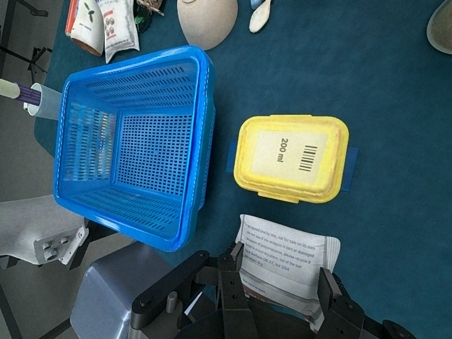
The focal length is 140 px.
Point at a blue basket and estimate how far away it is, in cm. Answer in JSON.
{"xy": [128, 214], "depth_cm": 24.1}
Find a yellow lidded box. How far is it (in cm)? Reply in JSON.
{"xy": [302, 168], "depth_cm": 12.1}
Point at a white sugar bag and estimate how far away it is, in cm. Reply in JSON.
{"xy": [119, 19], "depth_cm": 34.2}
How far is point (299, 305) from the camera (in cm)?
11.9
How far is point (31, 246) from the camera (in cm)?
32.3
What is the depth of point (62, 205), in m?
0.28
